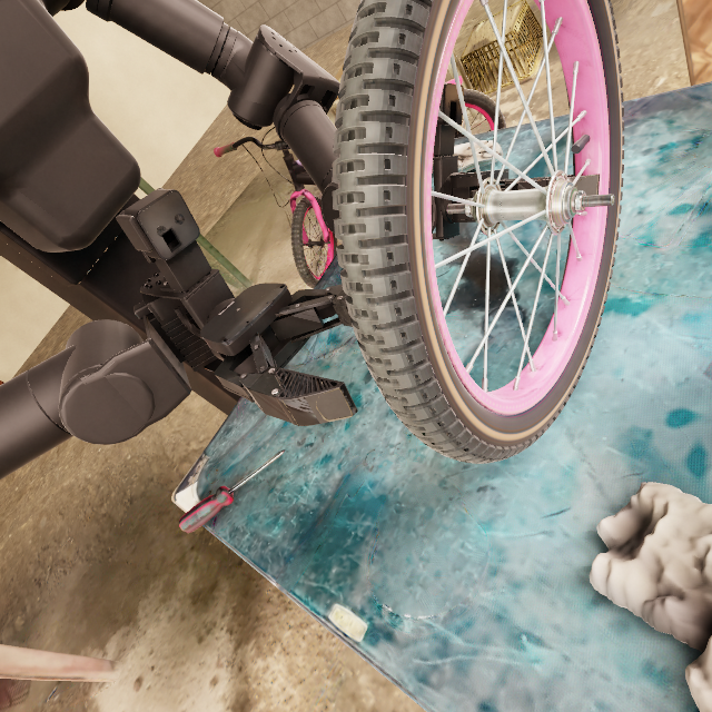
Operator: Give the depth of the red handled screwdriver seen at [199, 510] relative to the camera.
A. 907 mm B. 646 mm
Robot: B. 646 mm
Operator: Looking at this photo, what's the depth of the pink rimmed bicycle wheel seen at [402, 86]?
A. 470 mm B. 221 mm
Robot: B. 221 mm
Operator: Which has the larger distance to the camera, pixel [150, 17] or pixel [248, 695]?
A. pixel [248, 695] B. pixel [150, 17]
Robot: A. pixel [248, 695]
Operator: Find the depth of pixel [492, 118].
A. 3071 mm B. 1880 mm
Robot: B. 1880 mm
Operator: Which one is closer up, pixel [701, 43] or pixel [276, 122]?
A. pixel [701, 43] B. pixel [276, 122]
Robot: B. pixel [276, 122]
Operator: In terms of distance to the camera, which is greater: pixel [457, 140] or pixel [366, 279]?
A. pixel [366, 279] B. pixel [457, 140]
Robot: B. pixel [457, 140]
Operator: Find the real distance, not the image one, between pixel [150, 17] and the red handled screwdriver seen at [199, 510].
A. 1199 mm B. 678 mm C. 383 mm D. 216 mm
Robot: B. 678 mm
